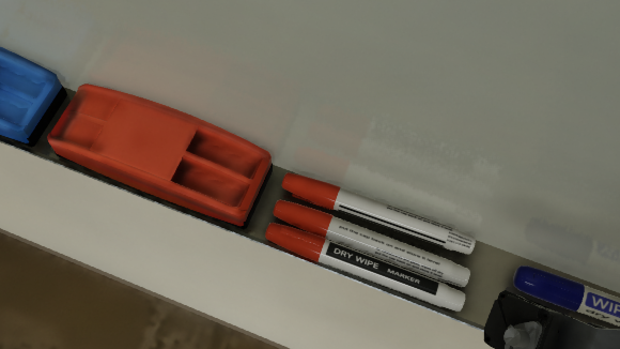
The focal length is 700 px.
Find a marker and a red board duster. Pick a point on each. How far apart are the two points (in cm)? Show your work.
Marker: at (454, 276), depth ≈ 45.7 cm
Red board duster: at (229, 177), depth ≈ 47.4 cm
Difference across the image ≈ 16.2 cm
Depth difference = 47.4 − 45.7 = 1.7 cm
Distance = √(difference across the image² + depth difference²) = √(16.2² + 1.7²) = 16.3 cm
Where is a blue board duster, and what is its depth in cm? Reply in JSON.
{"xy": [25, 103], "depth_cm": 50.4}
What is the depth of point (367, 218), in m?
0.479
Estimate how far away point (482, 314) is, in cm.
46.0
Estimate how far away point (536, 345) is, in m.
0.304
